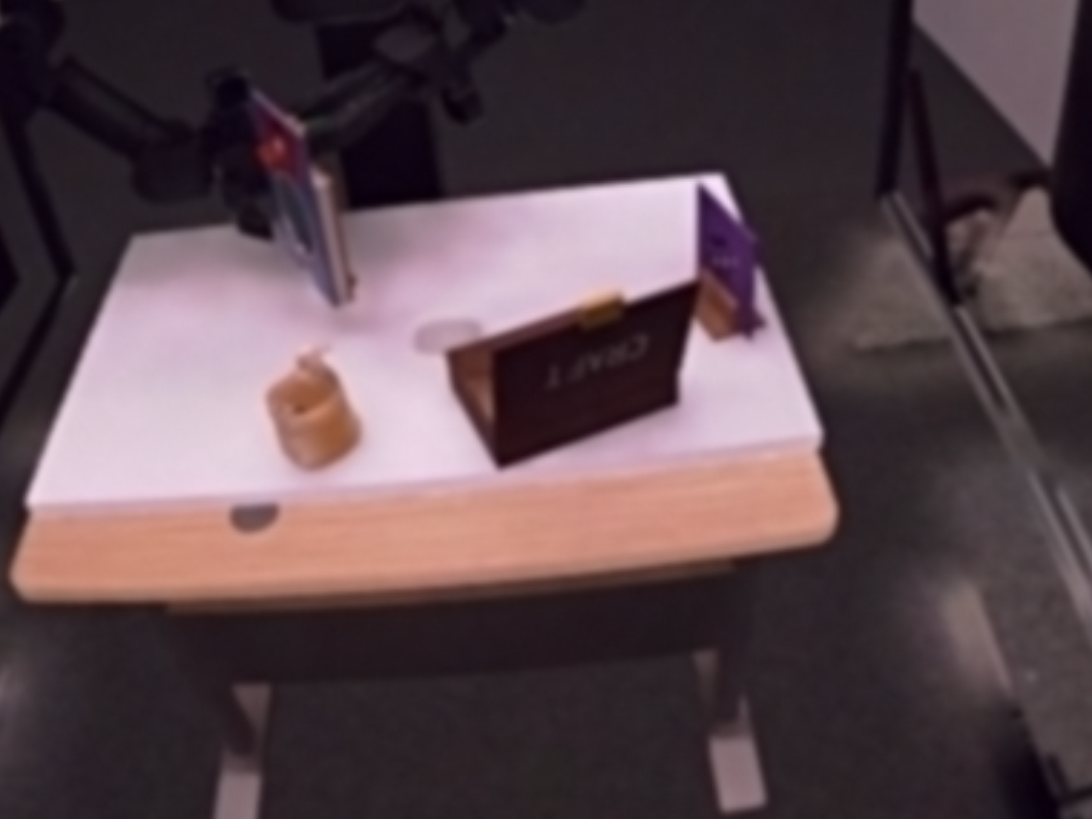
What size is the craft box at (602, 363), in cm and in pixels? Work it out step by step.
True size ≈ 22.6 cm
Edges: (465, 413), (689, 333)
Size in pixels = sqrt((689 - 465)^2 + (413 - 333)^2) = 238 px
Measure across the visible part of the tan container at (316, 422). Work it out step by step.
True size ≈ 10.0 cm
Edges: (293, 368), (333, 463)
Size in pixels = sqrt((333 - 293)^2 + (463 - 368)^2) = 103 px
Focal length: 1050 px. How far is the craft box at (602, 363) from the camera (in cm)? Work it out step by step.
Depth = focal length * true size / size in pixels = 1050 * 22.6 / 238 = 99.7 cm
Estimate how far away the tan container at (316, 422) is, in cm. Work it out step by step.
Depth = focal length * true size / size in pixels = 1050 * 10.0 / 103 = 101.9 cm
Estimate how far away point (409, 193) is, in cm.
164.0
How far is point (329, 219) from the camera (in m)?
1.049
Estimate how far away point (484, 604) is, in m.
1.143
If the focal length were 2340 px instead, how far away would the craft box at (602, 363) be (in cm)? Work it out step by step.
Depth = focal length * true size / size in pixels = 2340 * 22.6 / 238 = 222.2 cm
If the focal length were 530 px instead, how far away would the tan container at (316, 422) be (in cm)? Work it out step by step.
Depth = focal length * true size / size in pixels = 530 * 10.0 / 103 = 51.5 cm
